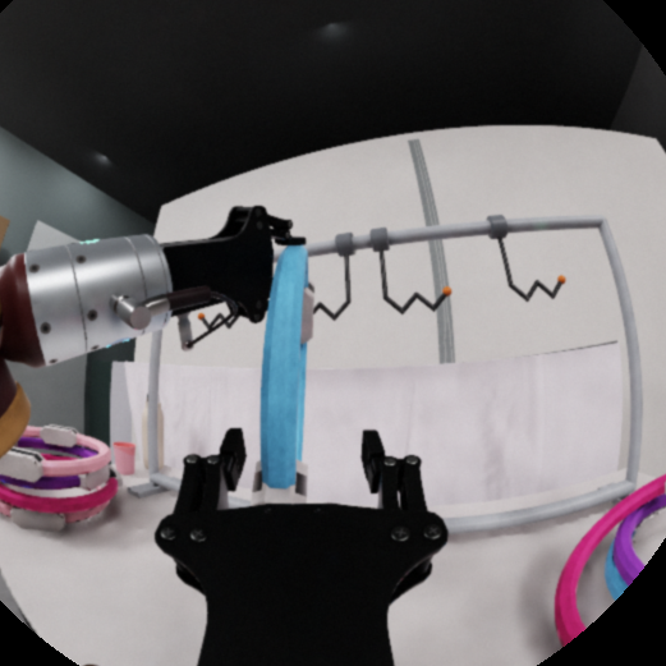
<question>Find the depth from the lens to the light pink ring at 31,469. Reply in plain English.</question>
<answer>Its depth is about 8 inches.</answer>
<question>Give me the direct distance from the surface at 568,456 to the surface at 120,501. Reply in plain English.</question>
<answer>roughly 38 inches</answer>
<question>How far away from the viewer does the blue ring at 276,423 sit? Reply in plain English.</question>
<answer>The depth is 6 inches.</answer>
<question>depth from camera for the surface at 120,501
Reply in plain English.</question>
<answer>16 inches from the camera.</answer>
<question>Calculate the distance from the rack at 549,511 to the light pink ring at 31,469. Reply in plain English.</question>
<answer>roughly 29 inches</answer>
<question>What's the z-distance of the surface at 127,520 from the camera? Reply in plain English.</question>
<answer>I'd estimate 14 inches.</answer>
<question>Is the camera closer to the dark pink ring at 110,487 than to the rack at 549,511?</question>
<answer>no</answer>
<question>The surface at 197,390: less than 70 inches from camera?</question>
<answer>yes</answer>
